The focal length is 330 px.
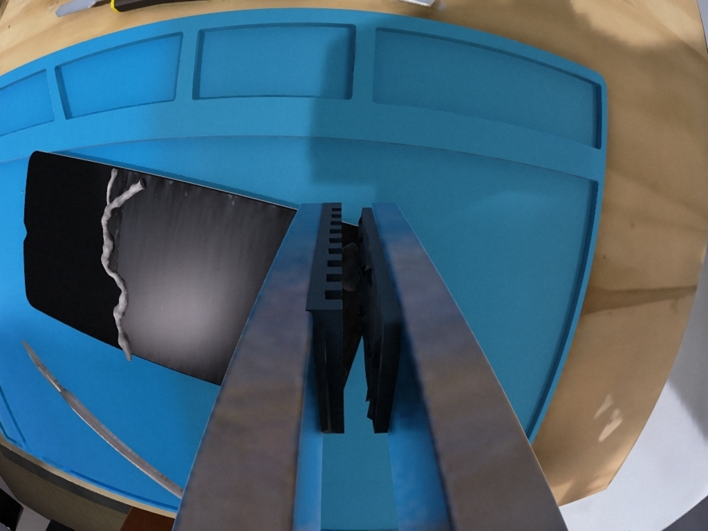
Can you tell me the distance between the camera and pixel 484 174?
0.11 meters

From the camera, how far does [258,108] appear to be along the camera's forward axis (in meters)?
0.10

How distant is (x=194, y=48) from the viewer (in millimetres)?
90

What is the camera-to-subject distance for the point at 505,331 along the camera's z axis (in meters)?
0.12

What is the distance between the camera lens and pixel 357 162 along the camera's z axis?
0.349 ft

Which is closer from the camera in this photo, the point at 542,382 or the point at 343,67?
the point at 343,67

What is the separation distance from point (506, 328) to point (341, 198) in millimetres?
84

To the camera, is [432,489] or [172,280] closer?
[432,489]

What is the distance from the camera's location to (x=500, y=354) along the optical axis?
0.419 ft

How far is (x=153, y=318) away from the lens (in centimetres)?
11.4

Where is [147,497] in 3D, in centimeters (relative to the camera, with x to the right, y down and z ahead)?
(-13.3, 14.9, 14.8)

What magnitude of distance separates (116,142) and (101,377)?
11.0cm

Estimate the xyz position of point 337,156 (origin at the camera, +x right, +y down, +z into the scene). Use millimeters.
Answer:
(-5, -36, 106)

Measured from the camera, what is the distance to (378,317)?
39mm

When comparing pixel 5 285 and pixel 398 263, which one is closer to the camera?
pixel 398 263

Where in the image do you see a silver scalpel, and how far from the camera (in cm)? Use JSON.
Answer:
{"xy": [43, 368], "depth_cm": 12.0}

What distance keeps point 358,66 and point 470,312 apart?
9.8 centimetres

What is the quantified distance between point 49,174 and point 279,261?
0.14m
